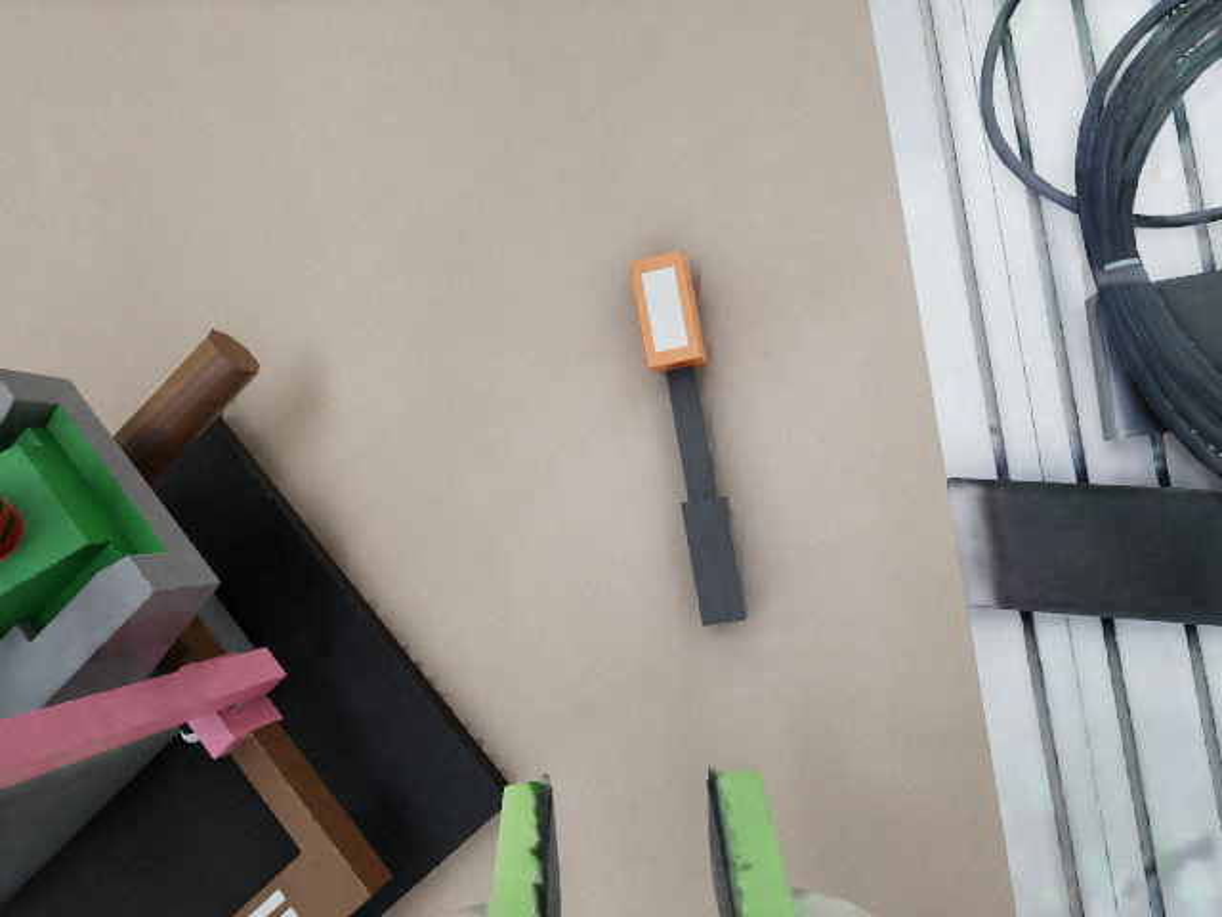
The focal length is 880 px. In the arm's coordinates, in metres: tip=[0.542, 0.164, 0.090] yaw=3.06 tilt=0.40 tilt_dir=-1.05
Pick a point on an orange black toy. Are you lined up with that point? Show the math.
Orange black toy: at (718, 579)
Spot straight below the gripper: (709, 694)
Offset right in the picture ≈ 0.005 m
Offset up in the picture ≈ 0.034 m
Picture right, in the arm's axes = (cos(yaw), sin(yaw)) = (cos(3.06), sin(3.06)) = (-0.997, 0.082)
Picture up, in the arm's axes = (-sin(yaw), cos(yaw)) = (-0.082, -0.997)
Move = offset right × picture right + offset up × picture up = 0.005 × (-0.997, 0.082) + 0.034 × (-0.082, -0.997) = (-0.008, -0.033) m
New position = tip + move = (0.542, 0.164) + (-0.008, -0.033) = (0.534, 0.131) m
Distance to move = √((-0.008)² + (-0.033)²) = 0.034 m
Lined up (within 0.02 m)? 0.034 ≥ 0.02, so no
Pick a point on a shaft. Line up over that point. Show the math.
Shaft: at (172, 413)
Spot straight below the gripper: (709, 694)
Offset right in the picture ≈ -0.134 m
Offset up in the picture ≈ 0.085 m
Picture right, in the arm's axes = (cos(yaw), sin(yaw)) = (cos(3.06), sin(3.06)) = (-0.997, 0.082)
Picture up, in the arm's axes = (-sin(yaw), cos(yaw)) = (-0.082, -0.997)
Move = offset right × picture right + offset up × picture up = -0.134 × (-0.997, 0.082) + 0.085 × (-0.082, -0.997) = (0.127, -0.096) m
New position = tip + move = (0.542, 0.164) + (0.127, -0.096) = (0.669, 0.068) m
Distance to move = √(0.127² + (-0.096)²) = 0.159 m
Lined up already (within 0.02 m)? 0.159 ≥ 0.02, so no
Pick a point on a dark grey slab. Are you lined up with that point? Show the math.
Dark grey slab: at (1131, 411)
Spot straight below the gripper: (709, 694)
Offset right in the picture ≈ 0.154 m
Offset up in the picture ≈ 0.082 m
Picture right, in the arm's axes = (cos(yaw), sin(yaw)) = (cos(3.06), sin(3.06)) = (-0.997, 0.082)
Picture up, in the arm's axes = (-sin(yaw), cos(yaw)) = (-0.082, -0.997)
Move = offset right × picture right + offset up × picture up = 0.154 × (-0.997, 0.082) + 0.082 × (-0.082, -0.997) = (-0.160, -0.069) m
New position = tip + move = (0.542, 0.164) + (-0.160, -0.069) = (0.382, 0.095) m
Distance to move = √((-0.160)² + (-0.069)²) = 0.174 m
Lined up (within 0.02 m)? 0.174 ≥ 0.02, so no
